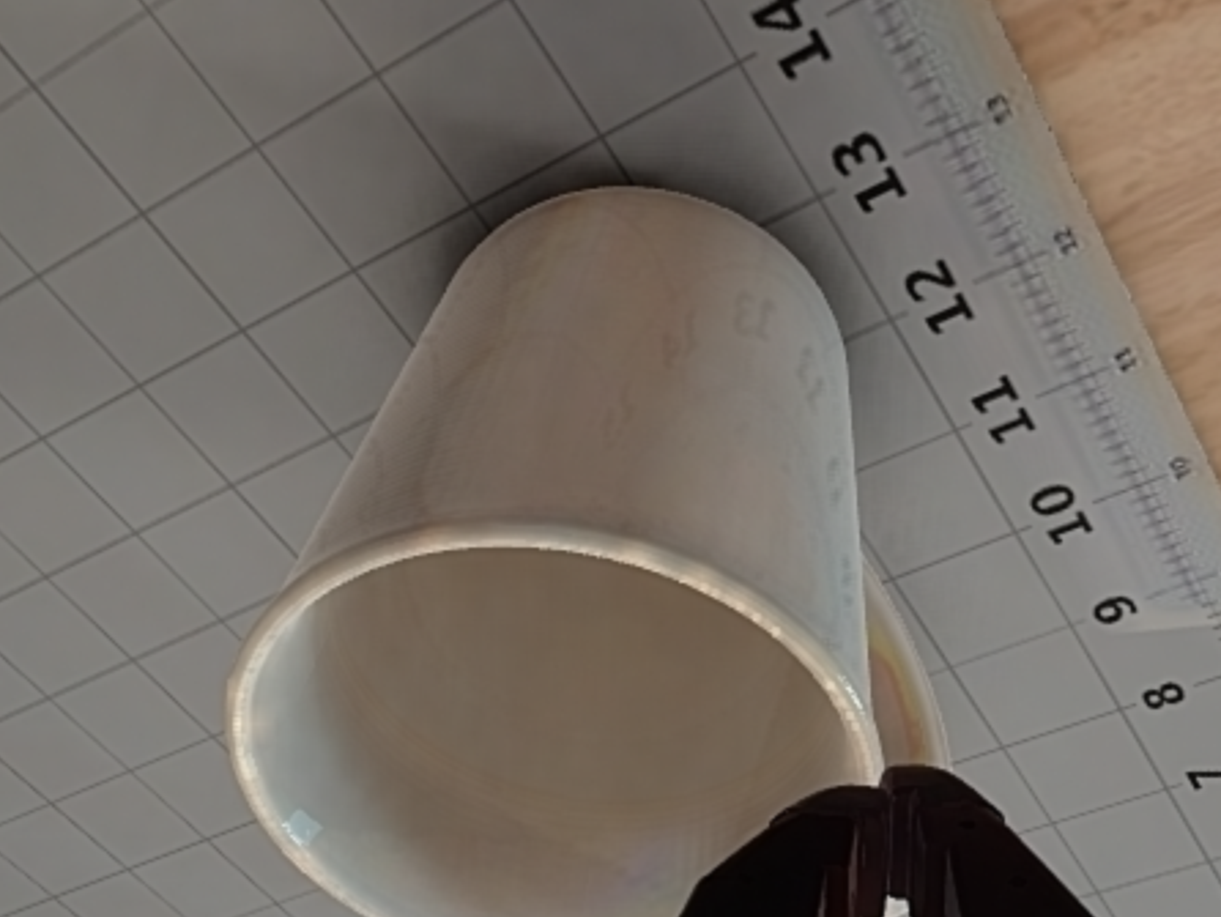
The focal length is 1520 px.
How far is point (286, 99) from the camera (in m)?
0.241
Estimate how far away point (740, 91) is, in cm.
23.3
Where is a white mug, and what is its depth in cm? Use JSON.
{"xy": [617, 636], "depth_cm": 25.5}
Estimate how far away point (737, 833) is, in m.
0.214
